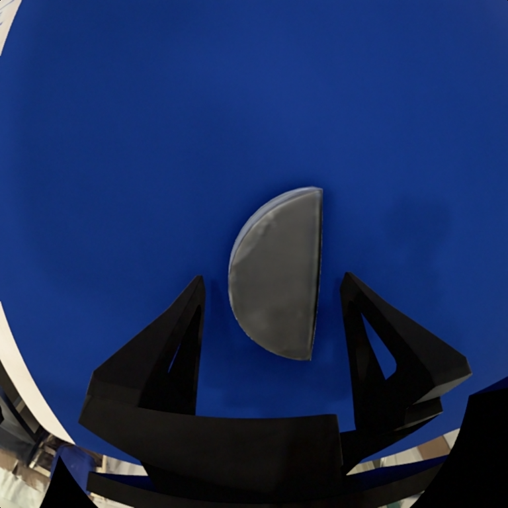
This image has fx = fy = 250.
| pixel (495, 116) lateral side relative to the gripper | Right |
| sideways move to pixel (103, 230) | 10.5 cm to the left |
| pixel (413, 136) side-to-side offset relative to the gripper | 9.4 cm to the right |
